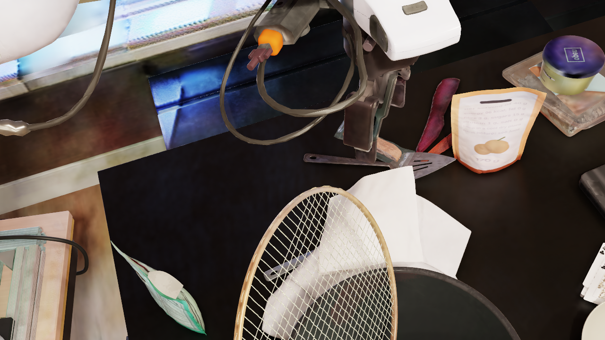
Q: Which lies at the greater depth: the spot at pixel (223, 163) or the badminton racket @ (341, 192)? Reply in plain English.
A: I think the spot at pixel (223, 163).
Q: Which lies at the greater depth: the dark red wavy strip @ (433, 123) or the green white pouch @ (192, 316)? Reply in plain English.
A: I think the dark red wavy strip.
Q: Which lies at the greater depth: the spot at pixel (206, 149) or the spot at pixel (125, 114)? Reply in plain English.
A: I think the spot at pixel (125, 114).
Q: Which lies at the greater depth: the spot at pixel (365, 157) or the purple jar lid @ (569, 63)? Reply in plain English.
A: I think the purple jar lid @ (569, 63).
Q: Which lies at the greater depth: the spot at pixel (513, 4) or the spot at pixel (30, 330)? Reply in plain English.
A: I think the spot at pixel (513, 4).
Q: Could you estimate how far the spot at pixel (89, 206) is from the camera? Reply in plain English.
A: The depth is 2.19 meters.
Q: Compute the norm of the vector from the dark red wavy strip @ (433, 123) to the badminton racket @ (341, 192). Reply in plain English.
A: About 0.60 meters.
